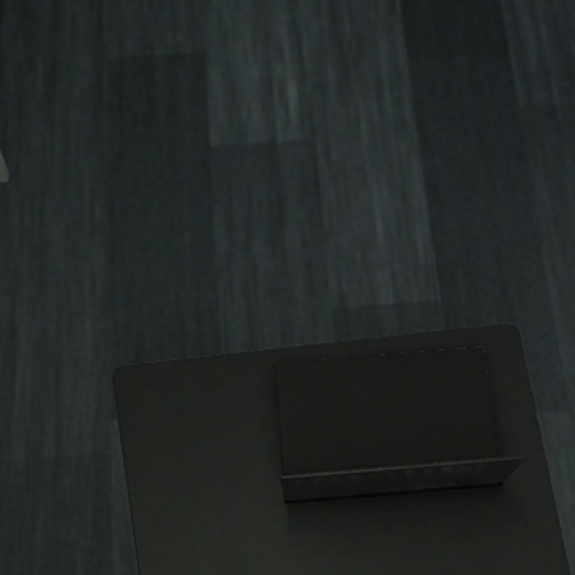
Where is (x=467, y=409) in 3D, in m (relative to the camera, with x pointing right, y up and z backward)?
(0.283, -0.192, -2.145)

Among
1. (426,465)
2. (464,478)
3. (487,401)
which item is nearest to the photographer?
(426,465)

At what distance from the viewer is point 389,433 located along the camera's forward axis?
2.128 metres

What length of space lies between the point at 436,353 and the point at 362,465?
23.2 centimetres

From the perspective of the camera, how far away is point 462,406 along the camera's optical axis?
7.047ft

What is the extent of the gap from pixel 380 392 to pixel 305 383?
0.120m

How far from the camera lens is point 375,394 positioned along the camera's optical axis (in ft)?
7.102

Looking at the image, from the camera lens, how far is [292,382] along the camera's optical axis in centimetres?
218.1

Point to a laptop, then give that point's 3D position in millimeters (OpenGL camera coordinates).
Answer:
(359,406), at (113, -187, -2155)

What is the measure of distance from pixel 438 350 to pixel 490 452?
196mm

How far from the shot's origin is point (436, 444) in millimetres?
2116

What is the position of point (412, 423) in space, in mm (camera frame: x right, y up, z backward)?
(196, -212, -2136)

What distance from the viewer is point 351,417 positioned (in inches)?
84.47

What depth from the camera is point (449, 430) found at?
2.127 metres

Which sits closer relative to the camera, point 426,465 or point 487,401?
point 426,465

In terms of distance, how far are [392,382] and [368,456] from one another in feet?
0.446

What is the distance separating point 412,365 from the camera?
86.18 inches
